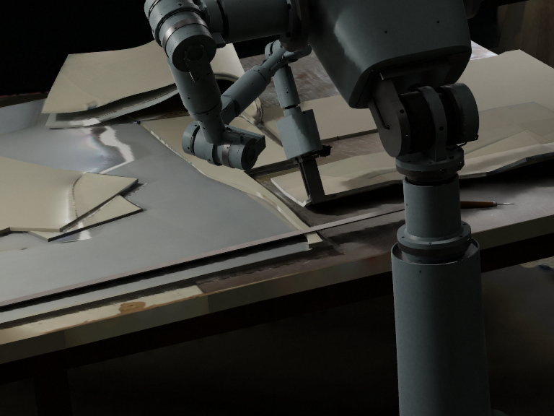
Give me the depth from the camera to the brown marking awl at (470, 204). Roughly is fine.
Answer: 4.5 m.
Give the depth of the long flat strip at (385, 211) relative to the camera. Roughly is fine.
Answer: 4.4 m.
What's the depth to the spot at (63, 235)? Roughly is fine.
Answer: 4.5 m.
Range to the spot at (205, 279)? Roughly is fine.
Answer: 4.2 m.
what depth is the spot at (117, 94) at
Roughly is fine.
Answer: 5.1 m.
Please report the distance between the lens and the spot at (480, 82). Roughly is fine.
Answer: 5.2 m.
